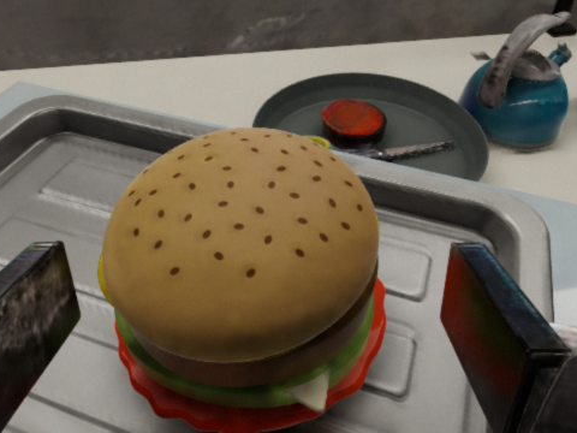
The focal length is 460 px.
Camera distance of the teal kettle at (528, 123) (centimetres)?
~50.3 cm
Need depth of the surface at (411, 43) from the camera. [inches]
~28.0 in
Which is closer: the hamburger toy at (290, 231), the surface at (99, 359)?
the hamburger toy at (290, 231)
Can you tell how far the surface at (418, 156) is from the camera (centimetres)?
~51.1 cm
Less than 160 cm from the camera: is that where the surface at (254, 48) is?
yes
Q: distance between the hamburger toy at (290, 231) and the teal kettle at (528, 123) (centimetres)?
~49.8 cm
